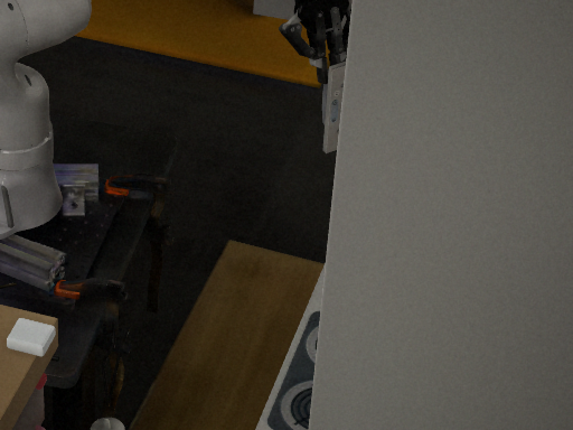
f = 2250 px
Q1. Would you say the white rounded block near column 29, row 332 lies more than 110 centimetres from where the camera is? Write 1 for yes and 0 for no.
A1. 1

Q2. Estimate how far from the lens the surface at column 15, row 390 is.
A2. 243 centimetres

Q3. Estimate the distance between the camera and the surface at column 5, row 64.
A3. 320 centimetres

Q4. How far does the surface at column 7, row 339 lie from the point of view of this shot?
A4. 247 centimetres

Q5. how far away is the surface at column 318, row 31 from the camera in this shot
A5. 313 centimetres

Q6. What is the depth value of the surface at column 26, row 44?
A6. 321 centimetres

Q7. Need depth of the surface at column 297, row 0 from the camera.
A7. 312 centimetres

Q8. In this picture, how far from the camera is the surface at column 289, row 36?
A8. 312 centimetres

